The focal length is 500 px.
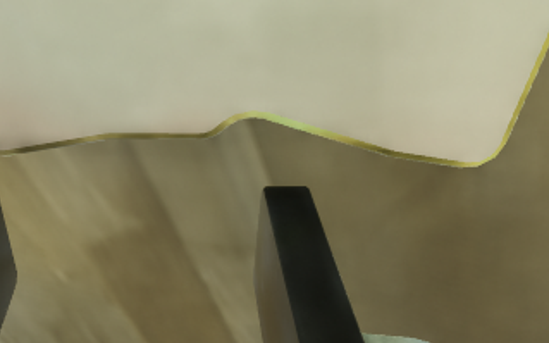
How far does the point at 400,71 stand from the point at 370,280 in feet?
0.314

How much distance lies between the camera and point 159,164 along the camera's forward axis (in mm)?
120

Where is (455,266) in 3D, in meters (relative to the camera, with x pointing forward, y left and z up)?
(0.156, -0.049, -0.027)

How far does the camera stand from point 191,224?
0.132 m

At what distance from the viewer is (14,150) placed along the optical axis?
0.221ft

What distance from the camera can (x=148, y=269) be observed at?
0.457ft

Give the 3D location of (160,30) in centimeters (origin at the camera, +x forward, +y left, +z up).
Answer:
(6.1, 1.4, 1.8)

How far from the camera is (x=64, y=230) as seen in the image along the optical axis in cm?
12.7

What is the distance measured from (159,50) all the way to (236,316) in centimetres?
11.1

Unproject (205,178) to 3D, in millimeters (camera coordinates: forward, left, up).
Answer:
(124, 18, -2)

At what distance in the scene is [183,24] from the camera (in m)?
0.061

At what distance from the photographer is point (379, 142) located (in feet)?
0.252

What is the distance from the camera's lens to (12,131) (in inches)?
2.57

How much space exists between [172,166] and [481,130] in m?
0.068

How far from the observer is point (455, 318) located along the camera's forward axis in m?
0.170
